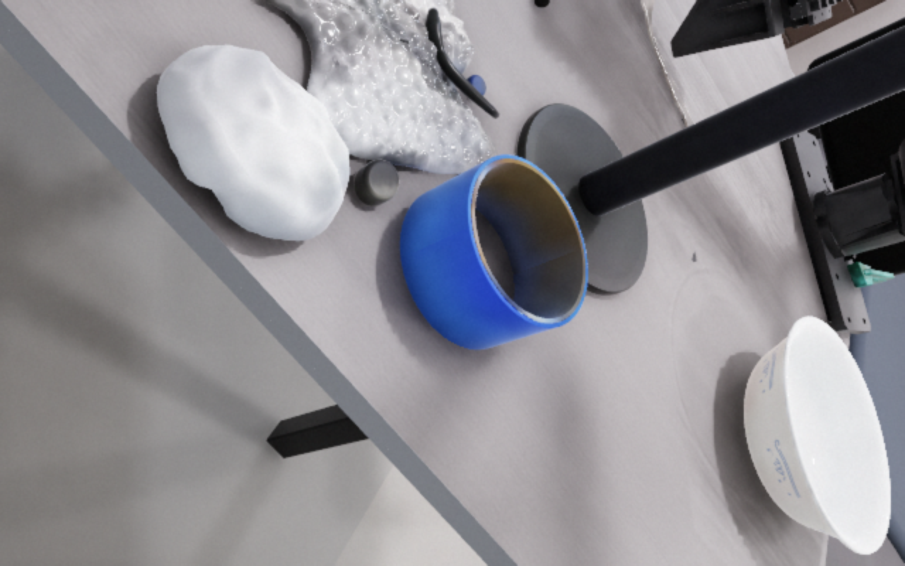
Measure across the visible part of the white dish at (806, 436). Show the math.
Actual size ≈ 12.8 cm
Edges: (786, 338), (845, 544)
Size in the image = √((845 - 786)² + (544 - 338)²) = 214 px
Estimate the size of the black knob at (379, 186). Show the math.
Actual size ≈ 1.7 cm
Edges: (366, 165), (387, 200)
Size in the image = √((387 - 366)² + (200 - 165)²) = 41 px
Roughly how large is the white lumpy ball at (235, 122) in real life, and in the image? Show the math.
Actual size ≈ 7.6 cm
Edges: (172, 63), (335, 215)
Size in the image = √((335 - 172)² + (215 - 63)²) = 223 px
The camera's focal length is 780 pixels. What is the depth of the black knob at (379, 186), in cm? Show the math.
Distance from the camera = focal length · actual size / size in the image = 780 · 1.7 / 41 = 32.3 cm
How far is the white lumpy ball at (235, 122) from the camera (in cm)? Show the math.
Distance from the camera = focal length · actual size / size in the image = 780 · 7.6 / 223 = 26.6 cm
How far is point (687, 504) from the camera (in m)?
0.451
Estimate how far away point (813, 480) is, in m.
0.562
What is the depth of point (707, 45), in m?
0.541
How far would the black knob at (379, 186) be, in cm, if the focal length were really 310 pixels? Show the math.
Distance from the camera = focal length · actual size / size in the image = 310 · 1.7 / 41 = 12.9 cm
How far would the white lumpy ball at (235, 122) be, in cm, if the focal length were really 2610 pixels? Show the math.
Distance from the camera = focal length · actual size / size in the image = 2610 · 7.6 / 223 = 89.0 cm
